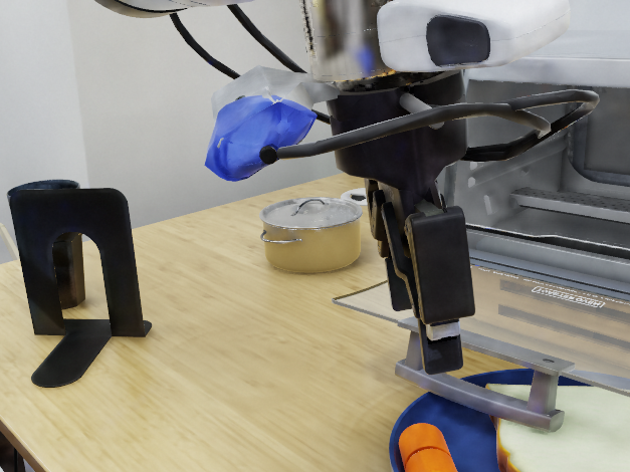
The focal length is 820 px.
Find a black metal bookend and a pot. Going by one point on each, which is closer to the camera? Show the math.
Black metal bookend: pixel (105, 207), depth ≈ 75.9 cm
Pot: pixel (344, 251), depth ≈ 93.2 cm
Compare the depths: 75.9 < 93.2
Answer: black metal bookend
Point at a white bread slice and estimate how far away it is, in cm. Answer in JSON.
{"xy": [570, 471], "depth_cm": 52.1}
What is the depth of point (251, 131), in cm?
37.3
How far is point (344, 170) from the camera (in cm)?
45.7
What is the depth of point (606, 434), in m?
0.555
